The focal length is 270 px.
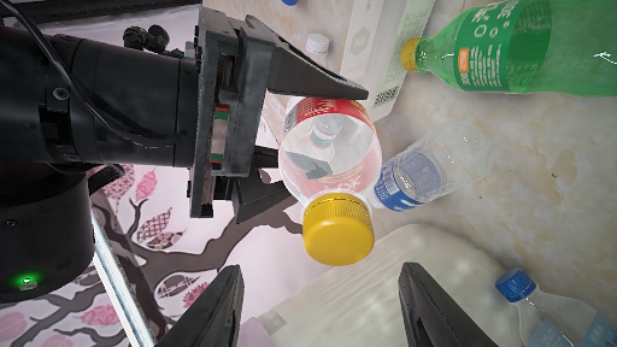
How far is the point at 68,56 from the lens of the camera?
110 millimetres

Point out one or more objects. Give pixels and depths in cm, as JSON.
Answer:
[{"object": "clear plastic bottle", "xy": [417, 178], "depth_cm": 26.9}]

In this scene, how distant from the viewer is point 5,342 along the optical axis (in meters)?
0.451

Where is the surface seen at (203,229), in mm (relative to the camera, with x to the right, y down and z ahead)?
(-238, 127, 618)

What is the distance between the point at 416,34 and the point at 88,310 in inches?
26.73

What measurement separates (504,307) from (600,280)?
0.079 meters

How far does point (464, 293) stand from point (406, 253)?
2.61 inches

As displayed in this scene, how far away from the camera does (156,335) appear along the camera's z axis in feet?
1.727

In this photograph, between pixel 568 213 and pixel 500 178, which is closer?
pixel 568 213

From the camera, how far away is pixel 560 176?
22.4cm

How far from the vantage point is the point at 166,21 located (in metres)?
0.740

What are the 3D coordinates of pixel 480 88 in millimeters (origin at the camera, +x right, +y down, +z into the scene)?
(125, -62, 200)

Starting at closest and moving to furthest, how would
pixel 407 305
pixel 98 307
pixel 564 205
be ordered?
pixel 407 305
pixel 564 205
pixel 98 307

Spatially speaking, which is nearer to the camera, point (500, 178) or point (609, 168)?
point (609, 168)

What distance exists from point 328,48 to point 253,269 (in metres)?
0.487

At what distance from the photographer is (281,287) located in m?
0.632

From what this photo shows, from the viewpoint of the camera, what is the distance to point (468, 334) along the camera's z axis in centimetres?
6.4

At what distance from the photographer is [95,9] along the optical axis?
24.95 inches
